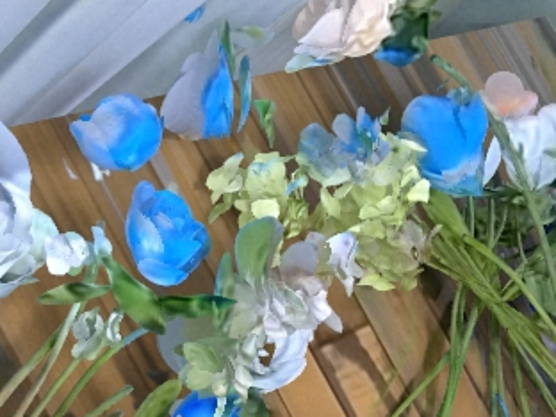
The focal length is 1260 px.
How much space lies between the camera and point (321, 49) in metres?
1.05

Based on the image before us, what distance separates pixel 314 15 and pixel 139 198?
0.34 m

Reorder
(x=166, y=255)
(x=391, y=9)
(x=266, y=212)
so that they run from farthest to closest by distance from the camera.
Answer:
(x=391, y=9)
(x=266, y=212)
(x=166, y=255)

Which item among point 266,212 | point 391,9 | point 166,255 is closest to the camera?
point 166,255

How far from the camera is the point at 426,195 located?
3.303 ft

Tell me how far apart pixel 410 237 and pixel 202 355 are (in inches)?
11.81

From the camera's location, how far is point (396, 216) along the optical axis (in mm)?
992

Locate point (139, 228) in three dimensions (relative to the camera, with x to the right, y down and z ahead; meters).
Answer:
(-0.084, 0.013, 0.776)

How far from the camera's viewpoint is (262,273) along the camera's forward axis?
84.7 centimetres

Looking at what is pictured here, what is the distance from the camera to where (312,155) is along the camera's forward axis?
3.341 feet

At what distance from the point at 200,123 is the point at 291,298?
0.21 metres

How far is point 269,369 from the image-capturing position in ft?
3.00

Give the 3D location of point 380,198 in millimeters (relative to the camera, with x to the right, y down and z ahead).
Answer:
(81, -8, 998)

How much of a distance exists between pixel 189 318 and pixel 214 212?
0.21m

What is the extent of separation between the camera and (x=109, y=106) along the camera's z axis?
2.695ft

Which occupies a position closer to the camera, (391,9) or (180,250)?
(180,250)

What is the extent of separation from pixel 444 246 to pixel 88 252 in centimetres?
38.6

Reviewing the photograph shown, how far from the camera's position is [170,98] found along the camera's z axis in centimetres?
93.3

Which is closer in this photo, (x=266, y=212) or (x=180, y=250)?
(x=180, y=250)

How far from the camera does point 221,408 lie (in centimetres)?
79.6

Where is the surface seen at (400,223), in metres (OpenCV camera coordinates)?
(0.098, 0.012, 1.015)

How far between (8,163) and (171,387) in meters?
0.17
